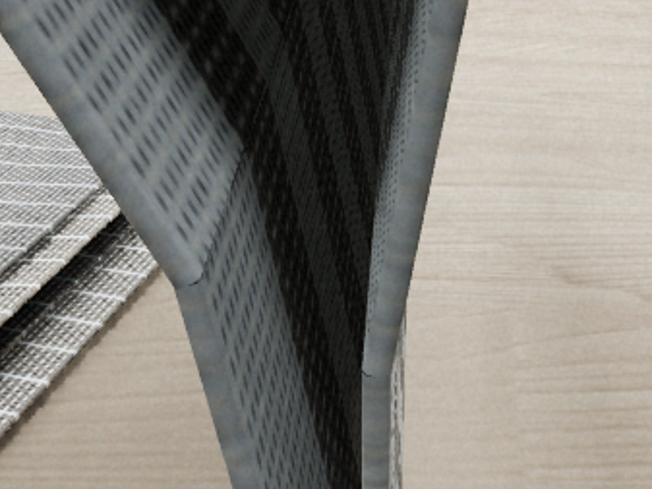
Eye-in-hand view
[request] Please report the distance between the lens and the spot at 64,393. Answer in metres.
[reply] 0.274
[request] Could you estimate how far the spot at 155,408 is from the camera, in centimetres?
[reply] 26.9
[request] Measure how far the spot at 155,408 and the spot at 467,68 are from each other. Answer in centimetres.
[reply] 24.7
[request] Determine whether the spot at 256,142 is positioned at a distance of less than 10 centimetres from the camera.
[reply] Yep
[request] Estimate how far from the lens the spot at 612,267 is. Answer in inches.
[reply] 12.8
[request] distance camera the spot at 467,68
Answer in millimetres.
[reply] 472
